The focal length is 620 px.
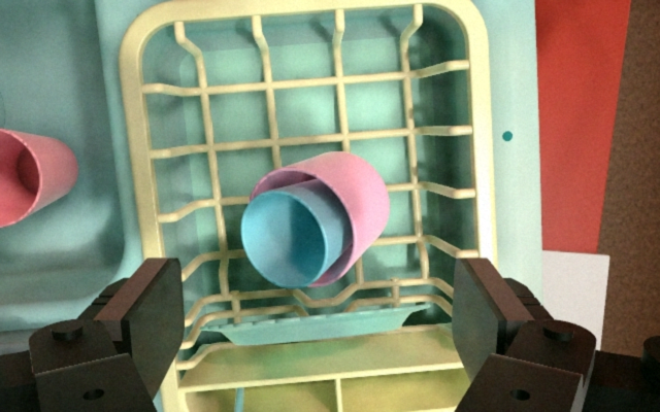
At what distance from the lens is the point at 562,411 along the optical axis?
73mm

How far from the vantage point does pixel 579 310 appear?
14.60 inches

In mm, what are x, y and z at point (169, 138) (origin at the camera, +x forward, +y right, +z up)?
(278, -72, 30)

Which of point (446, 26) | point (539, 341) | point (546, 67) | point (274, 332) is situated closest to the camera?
point (539, 341)

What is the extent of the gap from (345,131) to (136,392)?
210 millimetres

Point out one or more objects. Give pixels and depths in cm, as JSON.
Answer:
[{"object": "yellow dish rack", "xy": [480, 138], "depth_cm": 23.9}, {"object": "teal plate", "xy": [306, 329], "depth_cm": 21.2}]

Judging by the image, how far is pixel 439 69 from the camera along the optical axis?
0.245m

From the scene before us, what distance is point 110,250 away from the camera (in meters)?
0.307

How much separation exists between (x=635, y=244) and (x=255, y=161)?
3.437 feet

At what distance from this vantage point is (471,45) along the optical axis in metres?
0.235

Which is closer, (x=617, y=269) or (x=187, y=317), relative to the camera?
(x=187, y=317)

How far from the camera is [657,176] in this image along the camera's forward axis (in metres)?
1.123

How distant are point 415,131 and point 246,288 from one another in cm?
10.7

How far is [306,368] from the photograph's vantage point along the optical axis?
257 millimetres

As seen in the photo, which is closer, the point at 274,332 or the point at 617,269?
the point at 274,332

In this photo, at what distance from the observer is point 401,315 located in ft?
0.754

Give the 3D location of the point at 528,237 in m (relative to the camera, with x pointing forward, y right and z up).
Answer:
(0.255, 0.082, -0.013)

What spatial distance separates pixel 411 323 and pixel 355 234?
8.9cm
